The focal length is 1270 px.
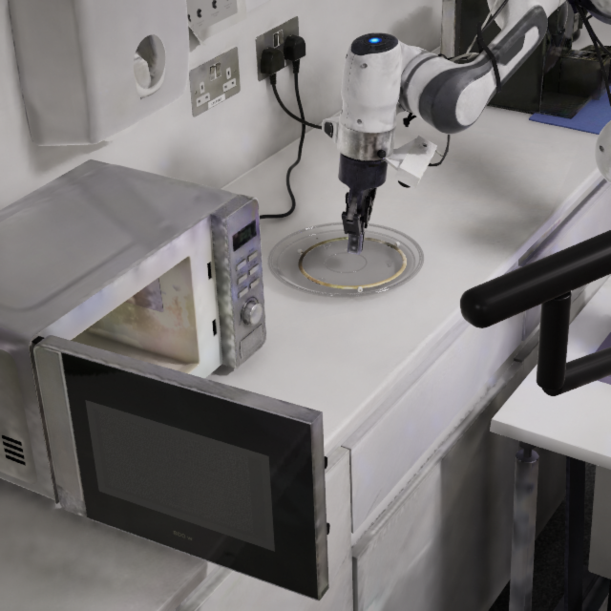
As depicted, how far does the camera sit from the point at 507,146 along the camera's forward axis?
97.23 inches

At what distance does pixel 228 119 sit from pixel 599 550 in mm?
994

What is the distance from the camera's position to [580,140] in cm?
248.1

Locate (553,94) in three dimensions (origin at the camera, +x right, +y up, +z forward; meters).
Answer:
(0.524, 0.448, 2.677)

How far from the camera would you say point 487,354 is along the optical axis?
2125mm

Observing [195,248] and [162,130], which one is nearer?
[195,248]

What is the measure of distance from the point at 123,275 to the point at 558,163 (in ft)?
3.676

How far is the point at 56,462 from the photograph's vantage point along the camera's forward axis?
149.6 centimetres

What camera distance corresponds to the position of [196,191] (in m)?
1.734

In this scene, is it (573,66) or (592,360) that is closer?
(592,360)

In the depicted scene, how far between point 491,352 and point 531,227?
22.7cm

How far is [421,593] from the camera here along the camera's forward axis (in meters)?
2.119

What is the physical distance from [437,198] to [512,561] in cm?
65.3

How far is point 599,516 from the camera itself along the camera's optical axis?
6.557ft

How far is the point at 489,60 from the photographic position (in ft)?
6.145

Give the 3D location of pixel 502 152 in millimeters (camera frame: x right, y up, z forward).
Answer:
(381, 296, 2447)

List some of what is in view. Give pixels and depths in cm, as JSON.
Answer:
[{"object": "glass turntable plate", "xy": [283, 255], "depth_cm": 209.3}, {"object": "drawer", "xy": [486, 348], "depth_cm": 211.4}, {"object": "wall socket", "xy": [229, 73], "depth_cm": 227.4}, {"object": "black plug", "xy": [298, 47], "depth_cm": 240.6}, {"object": "microwave", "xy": [118, 371], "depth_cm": 136.7}]

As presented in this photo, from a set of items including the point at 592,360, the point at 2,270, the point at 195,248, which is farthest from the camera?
the point at 195,248
